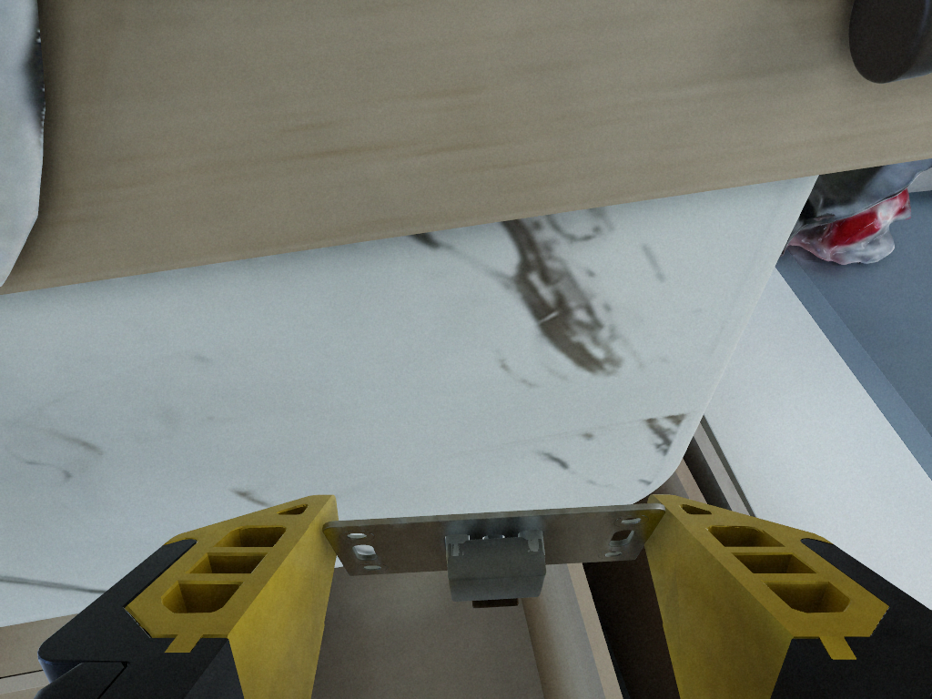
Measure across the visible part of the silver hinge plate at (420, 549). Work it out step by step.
True size ~ 7.4 cm
Edge pixels: (345, 567), (640, 551)
Size in the image = sqrt((640 - 345)**2 + (567 - 551)**2) = 295 px
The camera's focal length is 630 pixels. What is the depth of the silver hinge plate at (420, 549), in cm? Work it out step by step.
Depth = focal length * true size / size in the image = 630 * 7.4 / 295 = 15.8 cm
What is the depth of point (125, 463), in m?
0.25
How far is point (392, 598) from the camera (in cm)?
115.6
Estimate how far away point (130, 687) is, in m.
0.08
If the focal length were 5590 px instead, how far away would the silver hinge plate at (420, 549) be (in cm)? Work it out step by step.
Depth = focal length * true size / size in the image = 5590 * 7.4 / 295 = 140.2 cm
